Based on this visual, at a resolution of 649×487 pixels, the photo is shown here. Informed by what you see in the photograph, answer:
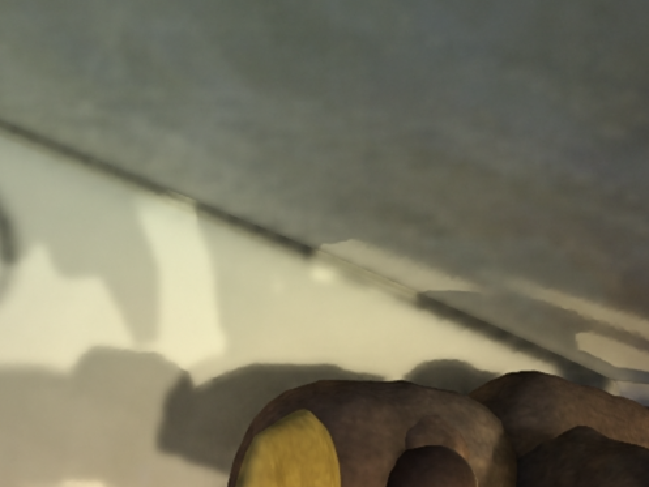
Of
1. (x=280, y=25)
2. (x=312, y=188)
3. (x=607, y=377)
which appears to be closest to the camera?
(x=280, y=25)

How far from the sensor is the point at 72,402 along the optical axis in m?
0.12

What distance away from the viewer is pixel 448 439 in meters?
0.10

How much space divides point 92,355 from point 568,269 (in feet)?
0.41

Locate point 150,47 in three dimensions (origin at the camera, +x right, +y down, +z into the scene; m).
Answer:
(-0.026, -0.030, 0.065)

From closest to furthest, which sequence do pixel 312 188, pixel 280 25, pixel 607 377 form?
pixel 280 25, pixel 312 188, pixel 607 377

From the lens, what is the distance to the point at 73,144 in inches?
4.61

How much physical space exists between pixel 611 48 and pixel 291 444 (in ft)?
0.22

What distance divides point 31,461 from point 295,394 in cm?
8.2

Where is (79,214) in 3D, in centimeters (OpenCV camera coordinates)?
(-7.0, -0.9, 12.4)

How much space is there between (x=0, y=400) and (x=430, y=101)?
0.13 meters

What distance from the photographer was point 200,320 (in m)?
0.13

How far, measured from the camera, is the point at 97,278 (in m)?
0.12

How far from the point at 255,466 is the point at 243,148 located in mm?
59

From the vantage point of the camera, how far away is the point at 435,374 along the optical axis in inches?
6.30

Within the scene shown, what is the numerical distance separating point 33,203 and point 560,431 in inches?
6.29

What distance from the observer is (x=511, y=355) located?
0.569 feet

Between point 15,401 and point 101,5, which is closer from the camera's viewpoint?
point 101,5

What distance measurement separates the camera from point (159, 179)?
125mm

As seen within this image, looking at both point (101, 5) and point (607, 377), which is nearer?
point (101, 5)

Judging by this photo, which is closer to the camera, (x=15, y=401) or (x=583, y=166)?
(x=583, y=166)

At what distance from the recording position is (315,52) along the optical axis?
0.06 meters

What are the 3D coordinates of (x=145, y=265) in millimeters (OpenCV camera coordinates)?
(-51, 6, 130)
